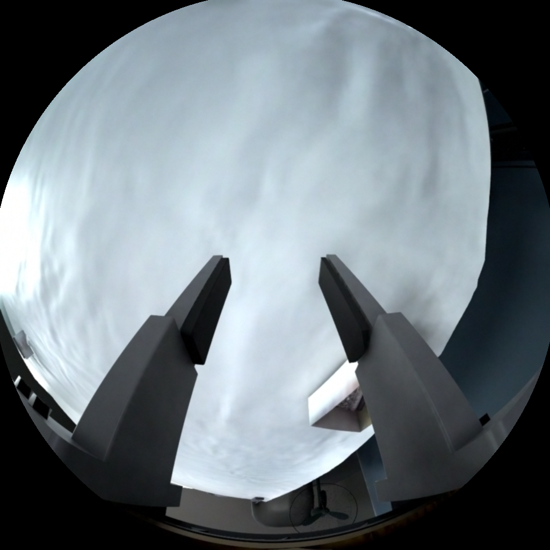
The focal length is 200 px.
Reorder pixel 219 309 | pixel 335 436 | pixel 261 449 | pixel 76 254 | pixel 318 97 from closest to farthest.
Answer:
pixel 219 309 → pixel 318 97 → pixel 76 254 → pixel 335 436 → pixel 261 449

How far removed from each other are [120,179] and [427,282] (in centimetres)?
35.4

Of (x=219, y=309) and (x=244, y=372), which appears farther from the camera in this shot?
(x=244, y=372)

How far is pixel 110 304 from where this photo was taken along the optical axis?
0.629 ft

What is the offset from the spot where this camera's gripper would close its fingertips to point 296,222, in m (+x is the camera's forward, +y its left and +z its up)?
(0.077, -0.018, 0.042)

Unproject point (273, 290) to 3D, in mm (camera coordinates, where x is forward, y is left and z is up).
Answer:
(176, 1, -14)

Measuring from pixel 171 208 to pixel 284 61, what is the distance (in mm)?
182

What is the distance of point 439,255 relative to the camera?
0.536ft

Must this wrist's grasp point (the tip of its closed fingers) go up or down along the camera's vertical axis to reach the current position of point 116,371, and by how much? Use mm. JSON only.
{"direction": "down", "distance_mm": 18}

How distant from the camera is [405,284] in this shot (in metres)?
0.176

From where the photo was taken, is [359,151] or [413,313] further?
[413,313]

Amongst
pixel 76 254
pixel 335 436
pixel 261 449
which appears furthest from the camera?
pixel 261 449

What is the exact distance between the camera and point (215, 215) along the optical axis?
0.158 meters

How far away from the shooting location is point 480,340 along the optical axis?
0.785 meters

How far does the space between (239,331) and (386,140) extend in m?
0.238

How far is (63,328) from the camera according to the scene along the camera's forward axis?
8.67 inches

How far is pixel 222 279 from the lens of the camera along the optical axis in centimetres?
6.8

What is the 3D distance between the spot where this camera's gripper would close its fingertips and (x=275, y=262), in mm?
87

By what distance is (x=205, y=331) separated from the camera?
4.8 centimetres

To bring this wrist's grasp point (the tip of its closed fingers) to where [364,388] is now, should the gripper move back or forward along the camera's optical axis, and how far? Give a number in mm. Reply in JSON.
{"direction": "back", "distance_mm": 42}

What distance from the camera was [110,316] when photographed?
197 mm

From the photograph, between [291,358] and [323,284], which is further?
[291,358]

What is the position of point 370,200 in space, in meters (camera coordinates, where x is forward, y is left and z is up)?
(0.149, -0.084, 0.066)

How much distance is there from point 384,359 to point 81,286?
33.5cm

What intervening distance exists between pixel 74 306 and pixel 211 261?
33.5 centimetres

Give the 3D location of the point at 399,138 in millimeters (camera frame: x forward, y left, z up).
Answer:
(127, -118, 130)

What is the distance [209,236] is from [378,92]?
221 millimetres
